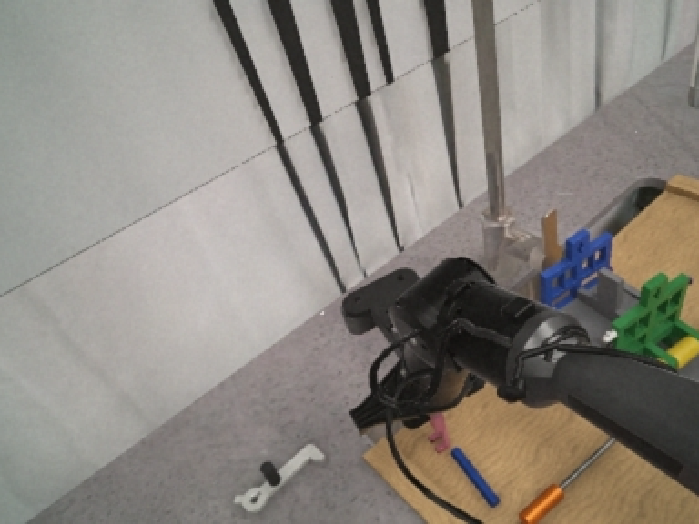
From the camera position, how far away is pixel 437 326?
1.148 ft

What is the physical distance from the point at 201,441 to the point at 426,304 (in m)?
0.453

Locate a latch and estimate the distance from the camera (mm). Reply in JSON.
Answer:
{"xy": [310, 453], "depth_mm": 643}

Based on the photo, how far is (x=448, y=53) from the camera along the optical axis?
2.541ft

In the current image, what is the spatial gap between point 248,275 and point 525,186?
19.52 inches

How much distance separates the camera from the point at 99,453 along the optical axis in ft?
2.292

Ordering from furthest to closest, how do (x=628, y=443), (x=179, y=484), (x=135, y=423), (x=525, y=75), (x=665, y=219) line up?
(x=525, y=75)
(x=665, y=219)
(x=135, y=423)
(x=179, y=484)
(x=628, y=443)

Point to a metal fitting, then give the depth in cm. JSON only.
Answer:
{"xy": [547, 253], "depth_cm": 68.8}

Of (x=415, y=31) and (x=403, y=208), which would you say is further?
(x=403, y=208)

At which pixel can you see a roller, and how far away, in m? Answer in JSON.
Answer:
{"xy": [688, 352], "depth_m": 0.594}

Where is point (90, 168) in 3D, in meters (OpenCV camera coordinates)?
(-0.248, -0.090, 0.562)

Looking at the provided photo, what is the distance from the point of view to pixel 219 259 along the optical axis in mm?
688

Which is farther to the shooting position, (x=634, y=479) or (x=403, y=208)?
(x=403, y=208)

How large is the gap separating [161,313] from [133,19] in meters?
0.315

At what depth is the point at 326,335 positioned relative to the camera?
785 mm

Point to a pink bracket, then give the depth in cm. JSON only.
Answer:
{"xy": [441, 432], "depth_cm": 61.1}

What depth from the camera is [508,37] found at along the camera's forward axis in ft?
2.736

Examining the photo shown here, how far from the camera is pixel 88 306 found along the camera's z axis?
0.614 meters

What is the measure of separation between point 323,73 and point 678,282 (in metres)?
0.461

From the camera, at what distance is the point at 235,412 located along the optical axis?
72.3 cm

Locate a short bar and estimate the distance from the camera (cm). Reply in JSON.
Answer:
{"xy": [463, 457], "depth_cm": 59.7}

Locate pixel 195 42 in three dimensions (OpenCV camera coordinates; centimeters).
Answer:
(-15.1, -21.7, 57.0)

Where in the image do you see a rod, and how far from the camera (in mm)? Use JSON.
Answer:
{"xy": [552, 492], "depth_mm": 541}
